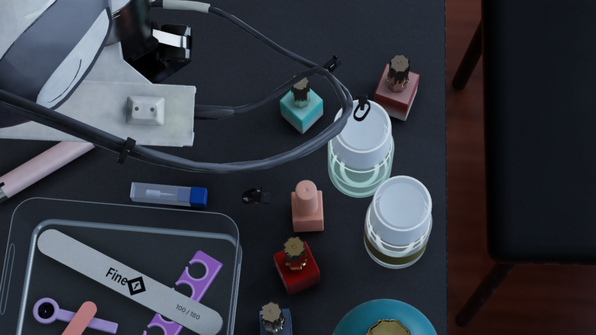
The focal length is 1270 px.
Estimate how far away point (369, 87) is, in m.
1.111
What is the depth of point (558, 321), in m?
1.788
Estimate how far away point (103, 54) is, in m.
0.836
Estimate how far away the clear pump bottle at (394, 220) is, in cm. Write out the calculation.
True span ≈ 5.3 cm
Edge pixels: (366, 212), (430, 231)
Apparent span = √((430 − 366)² + (231 − 212)²) = 67 px
Depth = focal length × true span ÷ apparent span = 1270 × 5.3 ÷ 67 = 100.5 cm
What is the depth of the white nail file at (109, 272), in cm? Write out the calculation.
True span ≈ 17.6 cm
Edge pixels: (39, 236), (221, 330)
Apparent span = √((221 − 39)² + (330 − 236)²) = 205 px
Depth = focal length × true span ÷ apparent span = 1270 × 17.6 ÷ 205 = 109.0 cm
